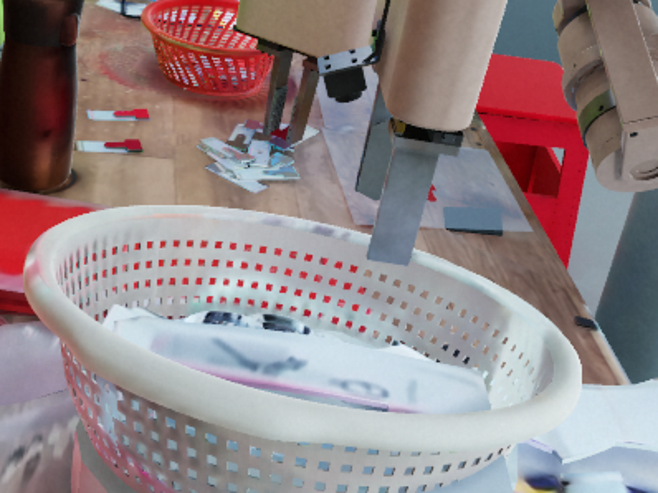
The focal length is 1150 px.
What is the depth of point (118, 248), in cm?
78.8
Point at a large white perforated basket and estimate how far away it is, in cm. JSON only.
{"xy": [171, 399], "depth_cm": 53.2}
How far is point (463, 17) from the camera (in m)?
0.598
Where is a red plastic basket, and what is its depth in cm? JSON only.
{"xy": [164, 7], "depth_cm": 134.5}
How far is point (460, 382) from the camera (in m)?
0.675
